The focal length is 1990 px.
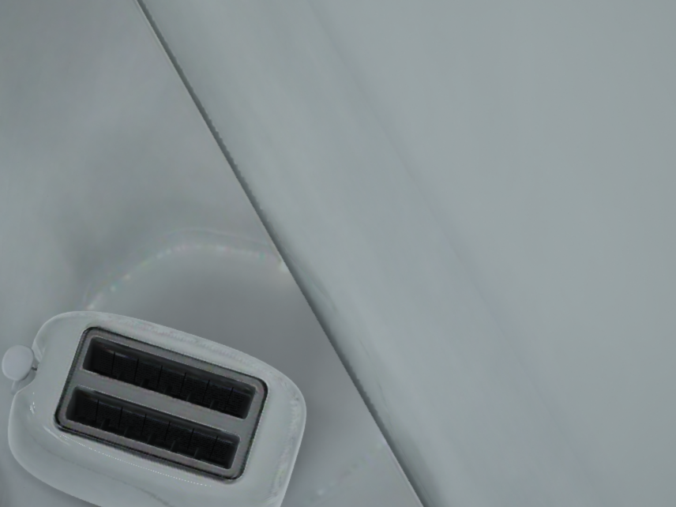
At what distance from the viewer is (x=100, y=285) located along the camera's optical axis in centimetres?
175.4

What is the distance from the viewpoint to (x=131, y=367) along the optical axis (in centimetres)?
164.5

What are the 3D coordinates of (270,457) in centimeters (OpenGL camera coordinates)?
(-5.3, -16.1, -156.6)

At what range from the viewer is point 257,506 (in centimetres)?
157.9

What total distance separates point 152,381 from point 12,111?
0.965 ft

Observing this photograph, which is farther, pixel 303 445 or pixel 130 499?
pixel 303 445

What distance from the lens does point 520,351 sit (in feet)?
4.304

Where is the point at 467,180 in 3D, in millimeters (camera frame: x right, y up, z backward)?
(81, 46, -1247)

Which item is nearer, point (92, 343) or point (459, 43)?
point (459, 43)

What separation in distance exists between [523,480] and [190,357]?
29.6cm

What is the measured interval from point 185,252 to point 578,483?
55.1cm

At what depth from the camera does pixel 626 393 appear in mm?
1170

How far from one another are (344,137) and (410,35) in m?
0.240

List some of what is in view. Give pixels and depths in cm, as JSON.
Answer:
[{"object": "white toaster", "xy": [137, 385], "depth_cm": 163.6}]

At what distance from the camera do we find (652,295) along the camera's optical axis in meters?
1.063

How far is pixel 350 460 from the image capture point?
1.740m

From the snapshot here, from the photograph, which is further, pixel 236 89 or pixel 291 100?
pixel 236 89

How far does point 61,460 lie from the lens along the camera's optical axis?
1.576m
